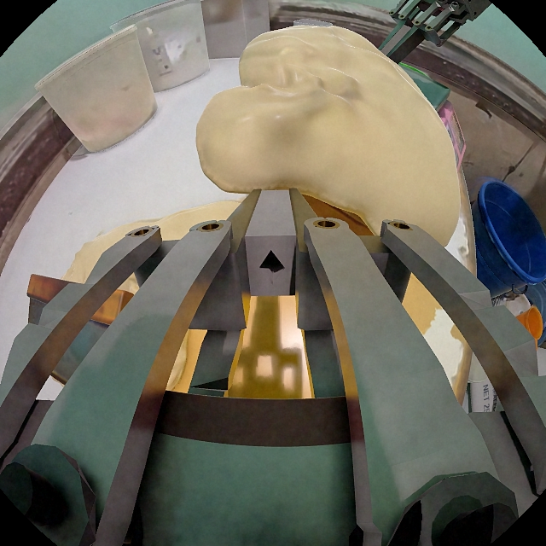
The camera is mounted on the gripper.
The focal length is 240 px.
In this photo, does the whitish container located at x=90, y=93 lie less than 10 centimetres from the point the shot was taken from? no
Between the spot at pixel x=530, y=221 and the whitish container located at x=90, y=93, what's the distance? roughly 165.9 centimetres
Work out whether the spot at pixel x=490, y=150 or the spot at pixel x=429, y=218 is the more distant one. the spot at pixel x=490, y=150
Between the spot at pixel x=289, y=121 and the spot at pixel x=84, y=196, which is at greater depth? the spot at pixel x=84, y=196
